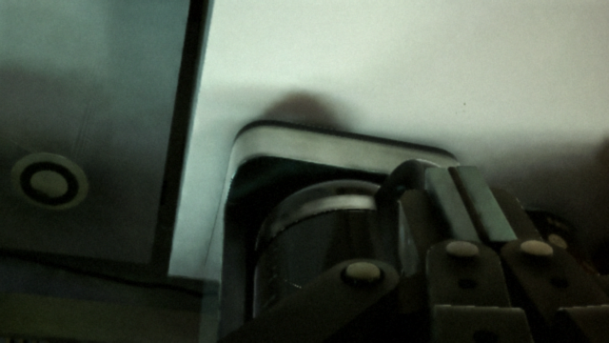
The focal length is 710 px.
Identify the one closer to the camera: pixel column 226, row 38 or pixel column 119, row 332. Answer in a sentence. Comparing pixel column 226, row 38 and pixel column 119, row 332, the smaller distance from the camera belongs to pixel column 226, row 38.
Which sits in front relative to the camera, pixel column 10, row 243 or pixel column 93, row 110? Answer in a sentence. In the comparison between pixel column 10, row 243 and pixel column 93, row 110, the closer to the camera is pixel column 93, row 110.
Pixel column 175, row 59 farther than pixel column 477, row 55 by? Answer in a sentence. Relative to the camera, pixel column 175, row 59 is deeper than pixel column 477, row 55 by 0.137 m.
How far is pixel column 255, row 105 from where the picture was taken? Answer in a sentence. Along the camera's viewing axis, pixel column 255, row 105 is 0.570 m out.
